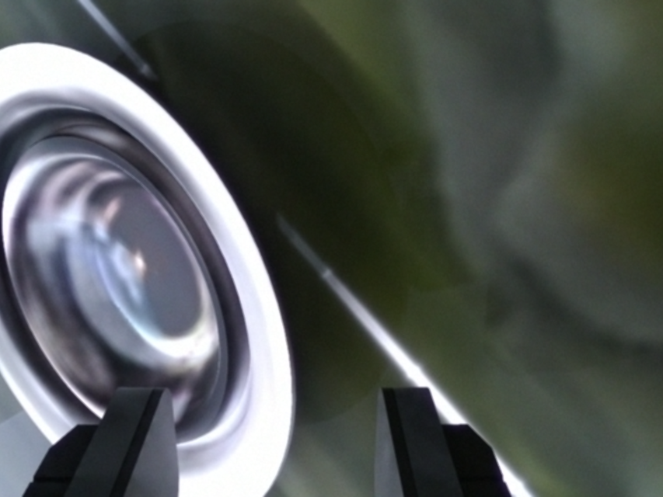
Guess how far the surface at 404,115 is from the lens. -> 10.5 cm
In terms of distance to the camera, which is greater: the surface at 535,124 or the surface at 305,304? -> the surface at 305,304
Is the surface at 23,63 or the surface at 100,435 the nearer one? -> the surface at 100,435
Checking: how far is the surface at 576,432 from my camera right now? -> 10.8 cm
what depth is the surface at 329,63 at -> 11.0 cm
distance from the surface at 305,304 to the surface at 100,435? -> 5.4 cm
